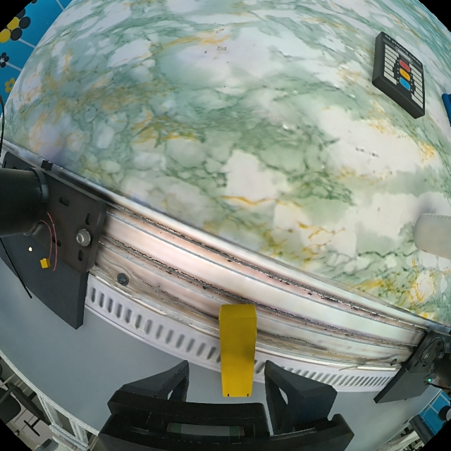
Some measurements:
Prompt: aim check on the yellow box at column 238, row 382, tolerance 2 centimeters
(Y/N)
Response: N

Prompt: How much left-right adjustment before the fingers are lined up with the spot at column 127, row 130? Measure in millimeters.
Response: 87 millimeters left, approximately.

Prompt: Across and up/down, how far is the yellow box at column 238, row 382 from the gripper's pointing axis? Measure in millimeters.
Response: It's 12 millimeters right and 31 millimeters down in the gripper's frame.

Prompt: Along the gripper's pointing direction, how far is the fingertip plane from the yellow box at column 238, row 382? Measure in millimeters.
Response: Looks like 16 millimeters.

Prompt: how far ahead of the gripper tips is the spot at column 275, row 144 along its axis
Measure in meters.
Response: About 0.007 meters.

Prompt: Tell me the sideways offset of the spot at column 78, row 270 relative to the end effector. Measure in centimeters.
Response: Roughly 13.3 centimeters left for the spot at column 78, row 270.

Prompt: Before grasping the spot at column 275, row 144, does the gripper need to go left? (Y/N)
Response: N

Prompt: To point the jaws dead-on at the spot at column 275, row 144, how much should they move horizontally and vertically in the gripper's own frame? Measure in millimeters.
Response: To line the gripper up with the spot at column 275, row 144 in its own frame, it should move 39 millimeters right and 179 millimeters up.

